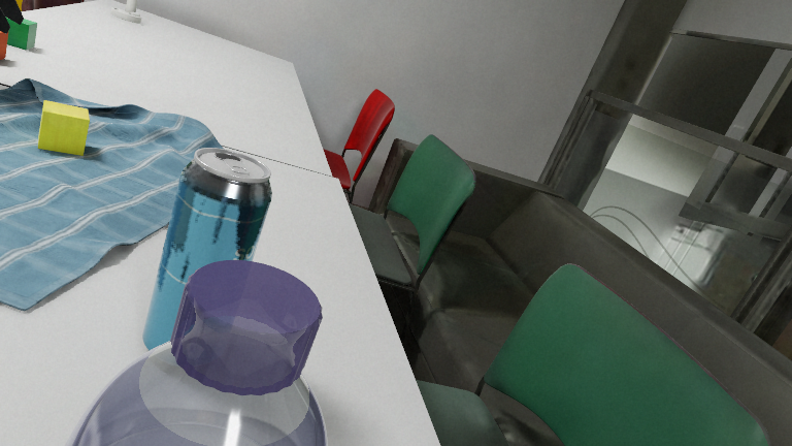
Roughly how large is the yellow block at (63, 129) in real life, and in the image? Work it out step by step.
True size ≈ 6.3 cm
Edges: (60, 151), (67, 105)
Apparent size = sqrt((67 - 60)^2 + (151 - 105)^2) = 47 px
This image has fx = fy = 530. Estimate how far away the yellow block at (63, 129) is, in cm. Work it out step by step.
Depth = focal length * true size / apparent size = 530 * 6.3 / 47 = 71.0 cm
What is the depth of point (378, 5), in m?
2.420
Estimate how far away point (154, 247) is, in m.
0.563
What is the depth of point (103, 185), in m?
0.643
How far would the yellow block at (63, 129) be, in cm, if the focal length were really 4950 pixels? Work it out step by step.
Depth = focal length * true size / apparent size = 4950 * 6.3 / 47 = 663.5 cm
